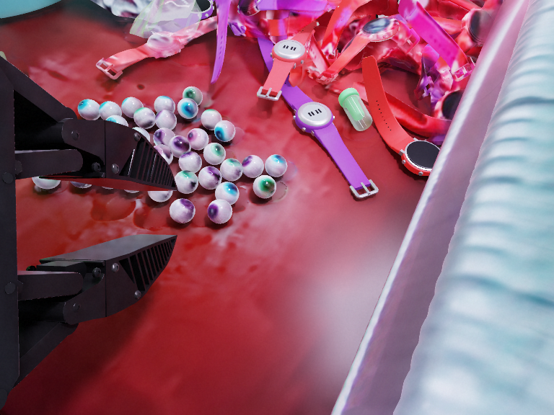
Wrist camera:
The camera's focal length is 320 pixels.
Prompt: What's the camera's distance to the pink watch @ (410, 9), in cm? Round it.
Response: The depth is 30 cm.

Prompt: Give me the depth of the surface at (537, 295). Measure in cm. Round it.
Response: 6 cm or so.

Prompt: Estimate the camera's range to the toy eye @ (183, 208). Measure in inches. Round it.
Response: Depth: 9 in.

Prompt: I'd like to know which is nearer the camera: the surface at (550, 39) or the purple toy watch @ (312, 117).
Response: Looks like the surface at (550, 39).

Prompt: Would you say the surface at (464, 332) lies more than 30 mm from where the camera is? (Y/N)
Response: Y

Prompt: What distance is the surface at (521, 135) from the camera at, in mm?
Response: 91 mm, roughly.

